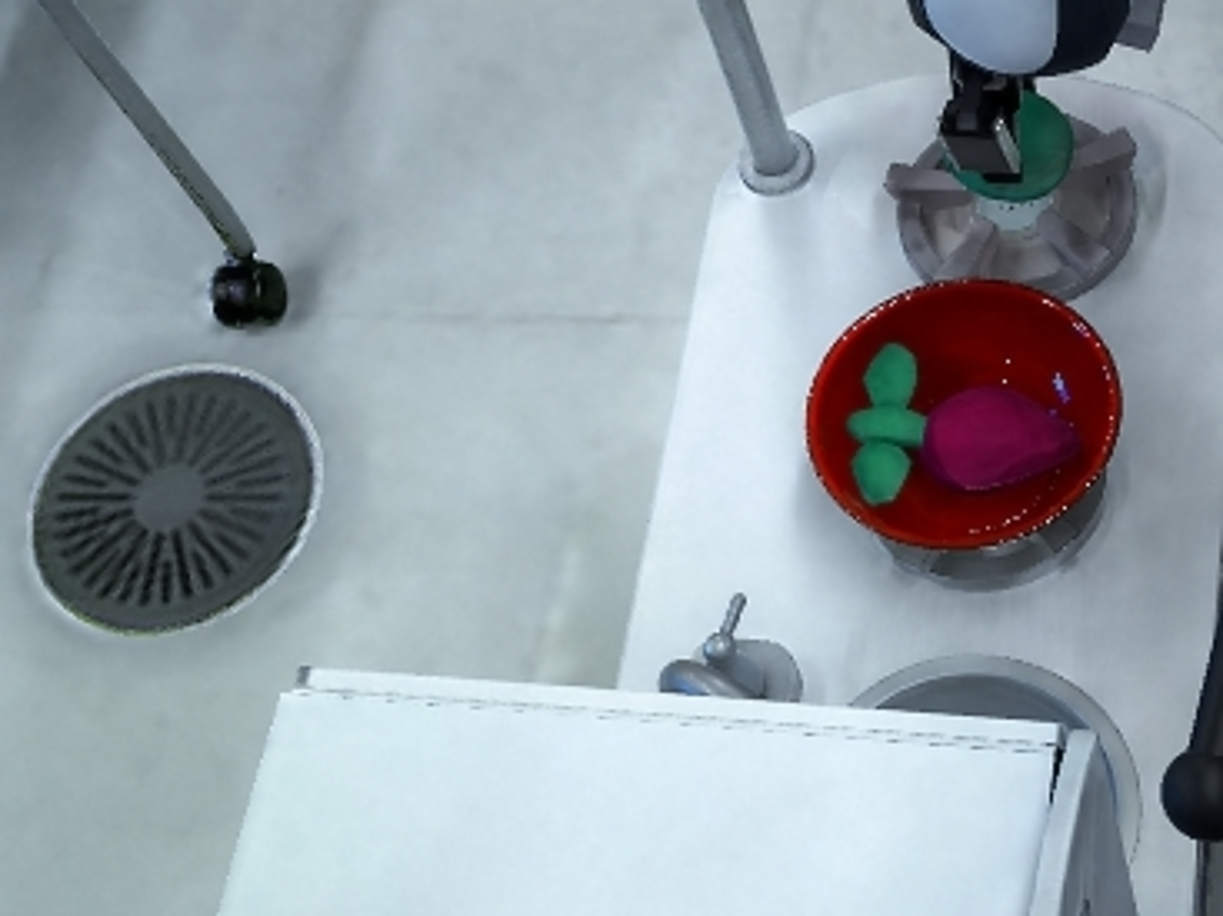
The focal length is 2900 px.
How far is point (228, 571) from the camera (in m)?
2.141
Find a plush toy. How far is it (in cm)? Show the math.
Position in the image: (984, 461)
Edges: (856, 412), (1027, 482)
Size in pixels = sqrt((1027 - 856)**2 + (482 - 412)**2) = 185 px
Actual size ~ 9.4 cm
Depth = focal length * actual size / size in pixels = 2900 * 9.4 / 185 = 147.4 cm
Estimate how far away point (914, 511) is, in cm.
149.2
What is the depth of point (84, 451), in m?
2.241
